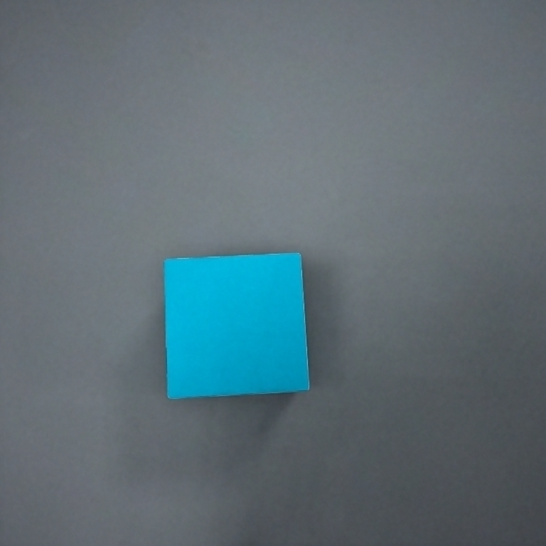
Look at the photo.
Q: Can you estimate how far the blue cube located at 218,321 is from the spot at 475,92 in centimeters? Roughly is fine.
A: 14
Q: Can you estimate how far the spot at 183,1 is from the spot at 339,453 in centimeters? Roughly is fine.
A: 17
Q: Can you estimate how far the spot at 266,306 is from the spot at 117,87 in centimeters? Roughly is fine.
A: 11
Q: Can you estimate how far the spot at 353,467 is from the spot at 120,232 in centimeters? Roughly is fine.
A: 11
